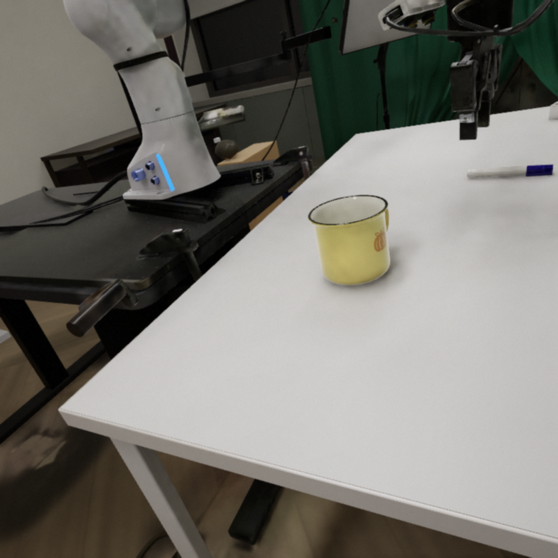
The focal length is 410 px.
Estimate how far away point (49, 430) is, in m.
1.47
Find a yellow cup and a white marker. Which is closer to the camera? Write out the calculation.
Yellow cup: at (342, 262), depth ~ 48.8 cm
White marker: at (493, 172), depth ~ 71.6 cm
Compare the depths: 48.8 < 71.6
Closer to the camera: yellow cup
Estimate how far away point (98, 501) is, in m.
1.16
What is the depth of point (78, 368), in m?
1.72
